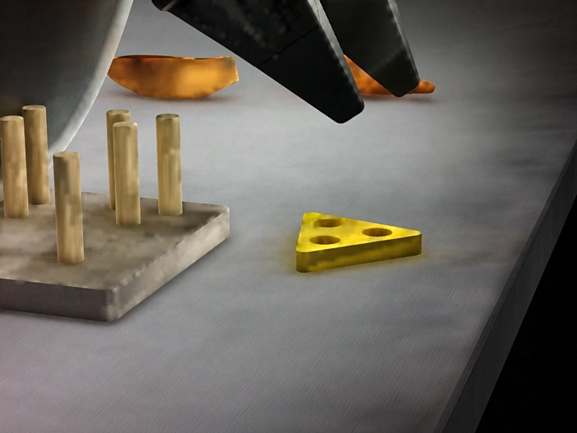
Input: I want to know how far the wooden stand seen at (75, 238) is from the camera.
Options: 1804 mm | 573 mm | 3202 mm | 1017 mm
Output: 573 mm
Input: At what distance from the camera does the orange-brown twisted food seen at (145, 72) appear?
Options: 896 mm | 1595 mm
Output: 896 mm
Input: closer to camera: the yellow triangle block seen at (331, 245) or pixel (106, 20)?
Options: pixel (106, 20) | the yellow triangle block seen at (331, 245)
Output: the yellow triangle block seen at (331, 245)
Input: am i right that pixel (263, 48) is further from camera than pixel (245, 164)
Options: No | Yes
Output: No
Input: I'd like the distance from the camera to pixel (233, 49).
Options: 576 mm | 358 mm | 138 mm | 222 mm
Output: 576 mm
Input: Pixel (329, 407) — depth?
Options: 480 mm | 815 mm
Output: 480 mm
